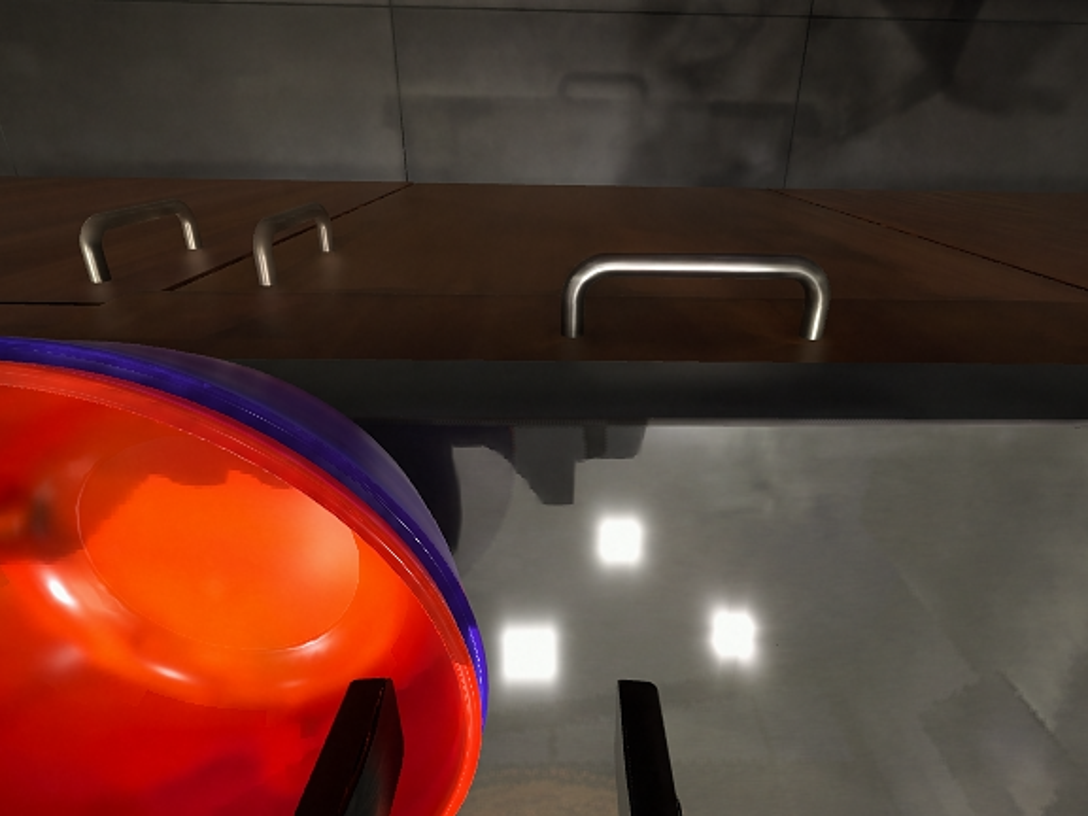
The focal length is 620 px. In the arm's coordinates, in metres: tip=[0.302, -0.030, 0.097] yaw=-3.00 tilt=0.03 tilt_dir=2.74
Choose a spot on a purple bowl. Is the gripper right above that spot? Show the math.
Purple bowl: at (199, 386)
Where the gripper would land: (523, 533)
Offset right in the picture ≈ -0.045 m
Offset up in the picture ≈ 0.062 m
Picture right, in the arm's axes = (cos(yaw), sin(yaw)) = (cos(-3.00), sin(-3.00)) = (-0.990, -0.141)
Picture up, in the arm's axes = (-sin(yaw), cos(yaw)) = (0.141, -0.990)
Move = offset right · picture right + offset up · picture up = -0.045 · (-0.990, -0.141) + 0.062 · (0.141, -0.990) = (0.053, -0.055) m
Goal = tip + move = (0.302, -0.030) + (0.053, -0.055) = (0.355, -0.085) m
Distance to move = √(0.053² + (-0.055)²) = 0.076 m
Lined up (within 0.02 m)? 0.076 ≥ 0.02, so no
